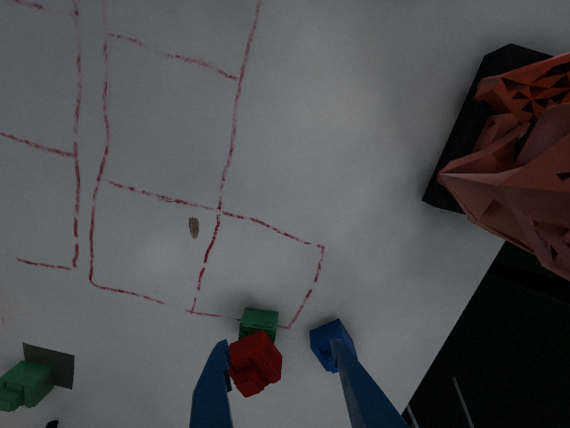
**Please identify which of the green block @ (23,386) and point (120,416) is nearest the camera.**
The green block @ (23,386)

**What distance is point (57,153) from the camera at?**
17.8 centimetres

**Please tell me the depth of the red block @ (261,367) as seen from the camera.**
16.2 centimetres

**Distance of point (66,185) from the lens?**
18.5 centimetres

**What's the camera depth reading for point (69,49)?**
15.5 centimetres

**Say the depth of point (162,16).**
14.5 centimetres

